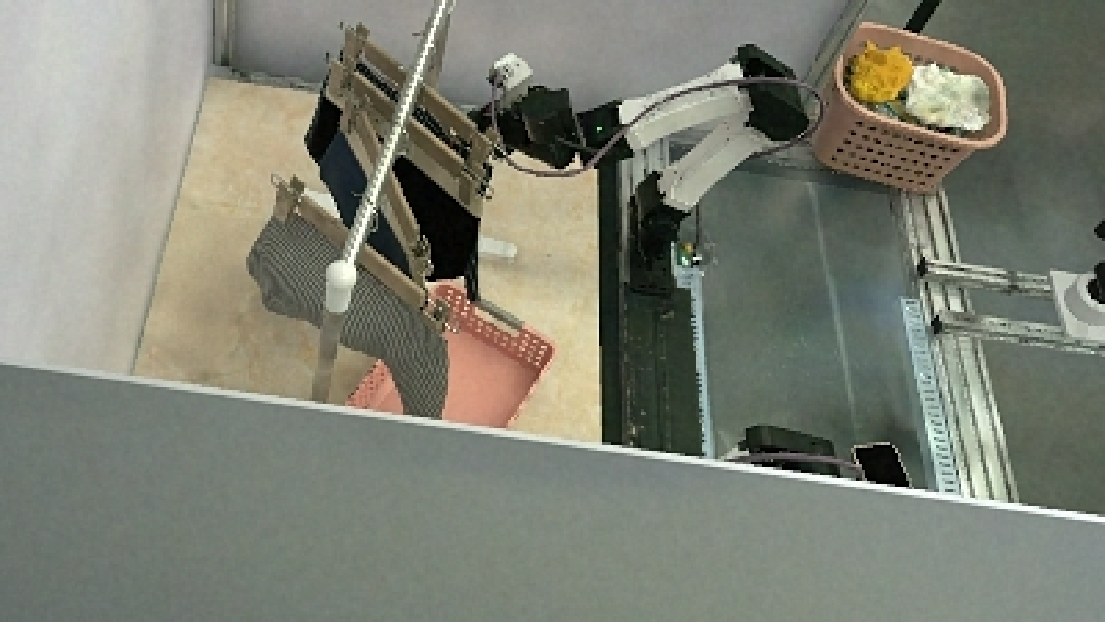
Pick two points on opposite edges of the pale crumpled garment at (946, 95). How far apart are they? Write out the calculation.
True size ≈ 14.1 cm
Edges: (906, 91), (988, 101)
Size in pixels = √((988 − 906)² + (101 − 91)²) = 83 px
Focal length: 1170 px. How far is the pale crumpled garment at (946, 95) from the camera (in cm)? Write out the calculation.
Depth = focal length × true size ÷ size in pixels = 1170 × 14.1 ÷ 83 = 198.8 cm
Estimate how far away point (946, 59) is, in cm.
210.2
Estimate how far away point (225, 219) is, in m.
1.890
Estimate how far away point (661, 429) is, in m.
1.767
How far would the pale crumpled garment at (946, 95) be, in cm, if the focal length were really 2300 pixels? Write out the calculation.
Depth = focal length × true size ÷ size in pixels = 2300 × 14.1 ÷ 83 = 390.7 cm
